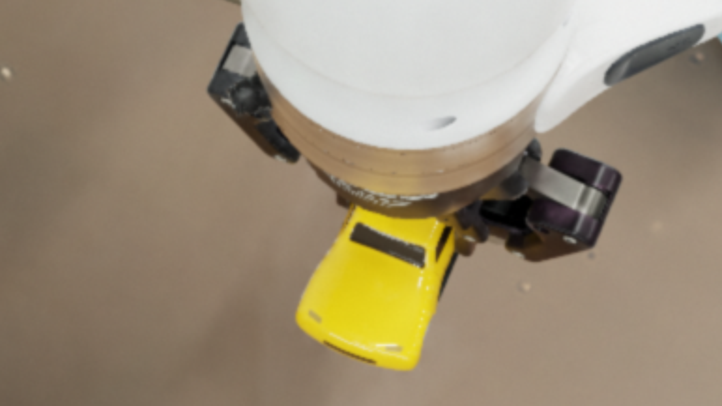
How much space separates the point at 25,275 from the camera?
0.834 metres

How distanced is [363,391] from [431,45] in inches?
16.50

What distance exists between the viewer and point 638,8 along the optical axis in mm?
510

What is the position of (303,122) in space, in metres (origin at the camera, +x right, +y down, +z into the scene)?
(-0.015, -0.021, 0.498)

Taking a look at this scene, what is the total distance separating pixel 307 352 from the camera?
0.820 metres

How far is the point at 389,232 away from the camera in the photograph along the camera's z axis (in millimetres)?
683

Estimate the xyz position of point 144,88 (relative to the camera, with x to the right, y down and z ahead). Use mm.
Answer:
(-96, -51, 854)

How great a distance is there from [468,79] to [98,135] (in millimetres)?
436

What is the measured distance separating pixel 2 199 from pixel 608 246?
26.6cm

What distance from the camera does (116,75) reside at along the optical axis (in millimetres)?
856

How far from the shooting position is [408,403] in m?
0.813

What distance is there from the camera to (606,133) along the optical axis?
831 millimetres

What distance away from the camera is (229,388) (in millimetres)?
818

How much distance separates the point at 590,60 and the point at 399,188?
63 millimetres

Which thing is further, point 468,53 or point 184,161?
point 184,161

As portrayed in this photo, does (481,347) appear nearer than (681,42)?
No

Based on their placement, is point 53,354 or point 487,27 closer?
point 487,27

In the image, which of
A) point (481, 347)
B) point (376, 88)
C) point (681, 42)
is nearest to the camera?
point (376, 88)

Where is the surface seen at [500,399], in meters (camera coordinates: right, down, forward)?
(0.059, 0.084, 0.812)

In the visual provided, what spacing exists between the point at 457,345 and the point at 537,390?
0.129ft

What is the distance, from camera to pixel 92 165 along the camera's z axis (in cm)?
84.6

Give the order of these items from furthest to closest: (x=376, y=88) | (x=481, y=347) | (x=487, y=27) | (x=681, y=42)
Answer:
(x=481, y=347) > (x=681, y=42) > (x=376, y=88) > (x=487, y=27)

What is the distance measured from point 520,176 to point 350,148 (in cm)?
11.7
